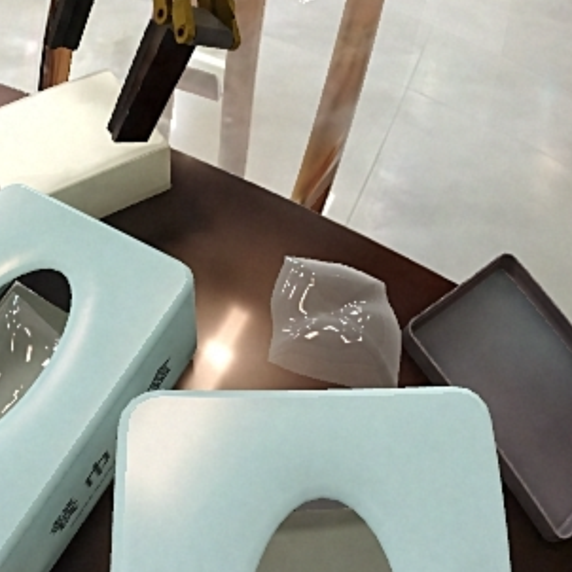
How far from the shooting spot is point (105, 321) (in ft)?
0.70

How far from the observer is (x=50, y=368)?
20.1 centimetres

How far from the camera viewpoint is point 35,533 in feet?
0.58

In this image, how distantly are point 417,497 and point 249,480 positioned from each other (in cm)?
4.6

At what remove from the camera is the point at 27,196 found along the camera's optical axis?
0.781 feet

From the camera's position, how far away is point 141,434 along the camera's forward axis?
5.43 inches

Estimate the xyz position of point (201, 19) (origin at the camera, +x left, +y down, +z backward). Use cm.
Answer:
(3.4, -11.9, -23.0)

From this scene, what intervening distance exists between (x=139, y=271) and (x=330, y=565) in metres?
0.14

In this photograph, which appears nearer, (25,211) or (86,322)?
(86,322)

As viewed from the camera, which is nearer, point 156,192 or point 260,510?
point 260,510

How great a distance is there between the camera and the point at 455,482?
0.14 meters

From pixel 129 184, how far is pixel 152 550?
0.24 meters

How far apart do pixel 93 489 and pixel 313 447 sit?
12.9 centimetres

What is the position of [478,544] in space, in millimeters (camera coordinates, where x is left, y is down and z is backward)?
(-55, 69, -137)

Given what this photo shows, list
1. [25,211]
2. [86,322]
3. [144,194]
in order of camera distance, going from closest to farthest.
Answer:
1. [86,322]
2. [25,211]
3. [144,194]

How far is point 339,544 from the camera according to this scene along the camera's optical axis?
200 millimetres

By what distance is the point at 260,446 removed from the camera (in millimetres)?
142

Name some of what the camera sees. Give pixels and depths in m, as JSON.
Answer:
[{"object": "dark grey tray", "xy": [489, 334], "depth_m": 0.332}, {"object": "clear plastic wrapper", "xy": [322, 334], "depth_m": 0.302}]
